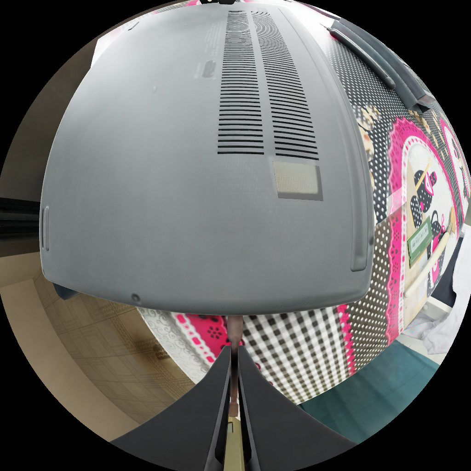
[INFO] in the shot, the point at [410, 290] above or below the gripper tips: Above.
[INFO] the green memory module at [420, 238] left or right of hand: Right.
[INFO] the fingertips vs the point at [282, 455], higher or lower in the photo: Higher.
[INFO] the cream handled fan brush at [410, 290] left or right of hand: Right.
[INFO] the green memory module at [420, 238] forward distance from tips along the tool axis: 0.03 meters.
